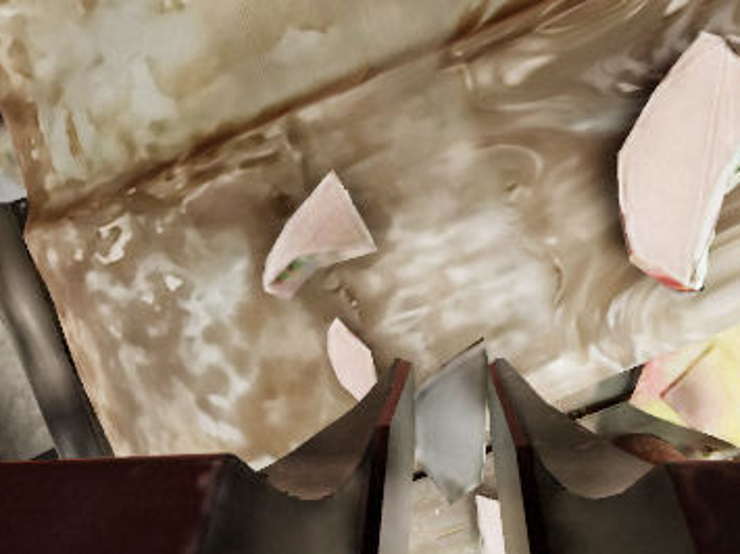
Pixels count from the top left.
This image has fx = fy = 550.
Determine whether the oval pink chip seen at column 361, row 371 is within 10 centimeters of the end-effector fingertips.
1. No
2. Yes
2.
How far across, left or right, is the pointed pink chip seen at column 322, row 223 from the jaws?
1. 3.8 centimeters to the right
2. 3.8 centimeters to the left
2.
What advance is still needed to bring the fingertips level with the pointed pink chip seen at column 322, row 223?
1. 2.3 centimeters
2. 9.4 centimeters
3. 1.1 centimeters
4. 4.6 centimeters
4.
